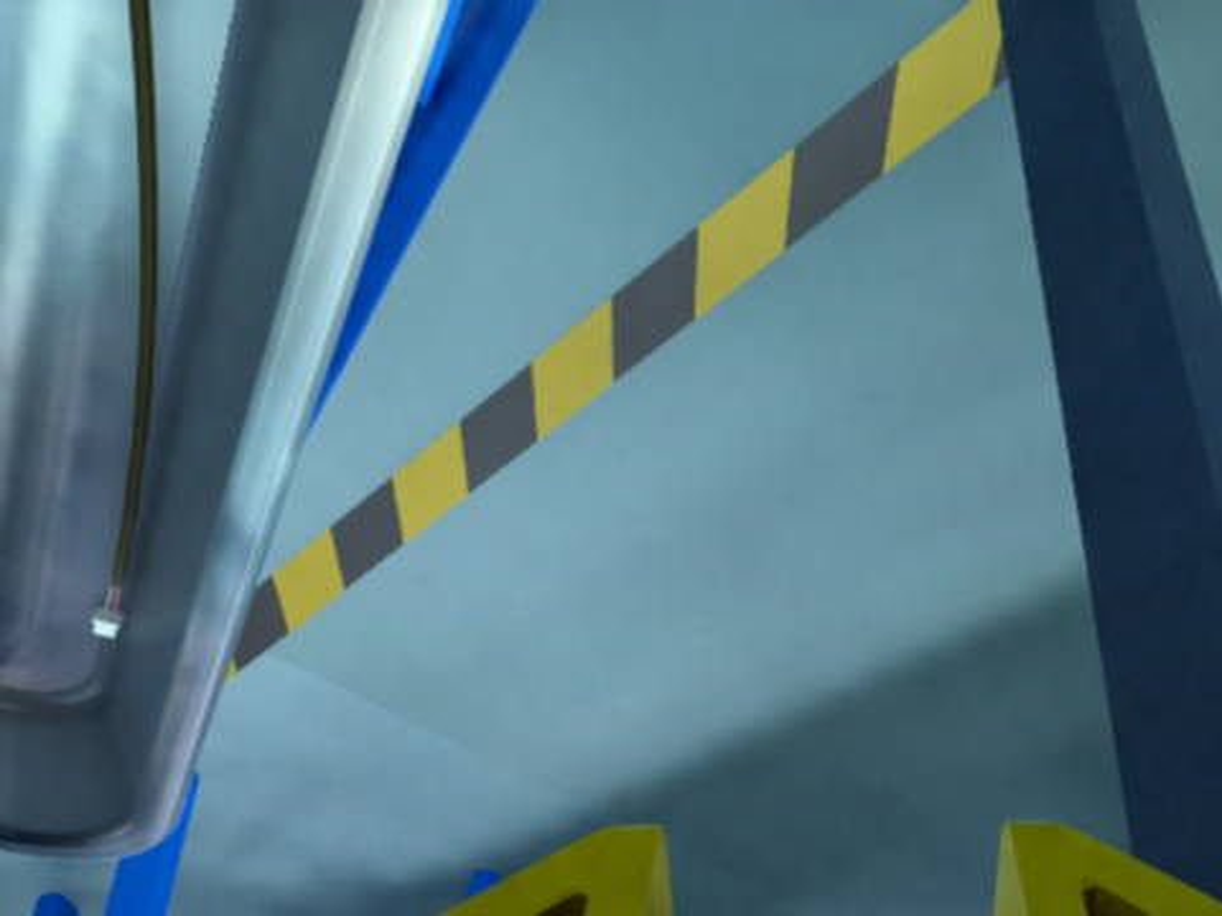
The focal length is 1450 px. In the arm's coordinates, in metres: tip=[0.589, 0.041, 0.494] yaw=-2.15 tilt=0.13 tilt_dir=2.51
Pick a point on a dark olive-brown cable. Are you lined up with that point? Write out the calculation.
Dark olive-brown cable: pixel (108, 622)
Going straight down, the gripper lands: above the picture
Gap right in the picture: about -0.182 m
Gap up in the picture: about -0.198 m
Picture right, in the arm's axes = (cos(yaw), sin(yaw)) = (cos(-2.15), sin(-2.15)) = (-0.547, -0.837)
Picture up, in the arm's axes = (-sin(yaw), cos(yaw)) = (0.837, -0.547)
Move = gap right * picture right + gap up * picture up = -0.182 * (-0.547, -0.837) + (-0.198) * (0.837, -0.547) = (-0.066, 0.261) m
Goal = tip + move = (0.589, 0.041) + (-0.066, 0.261) = (0.523, 0.302) m
Distance to move = sqrt((-0.066)^2 + 0.261^2) = 0.269 m
Lined up (within 0.02 m)? 0.269 >= 0.02, so no
